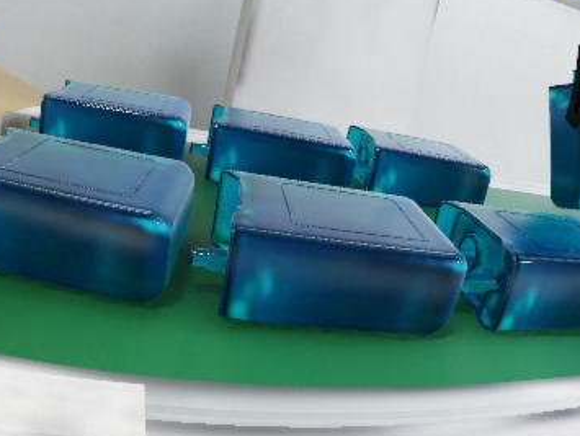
- farther target (the spot at pixel 575,255, the blue plastic container at 280,253): the spot at pixel 575,255
- farther target (the spot at pixel 311,311, the spot at pixel 46,102): the spot at pixel 46,102
- farther target (the spot at pixel 267,118, the spot at pixel 245,252): the spot at pixel 267,118
- farther target (the spot at pixel 227,131, the spot at pixel 420,325): the spot at pixel 227,131
- range the spot at pixel 311,311 to the blue plastic container at 280,253: 34 millimetres
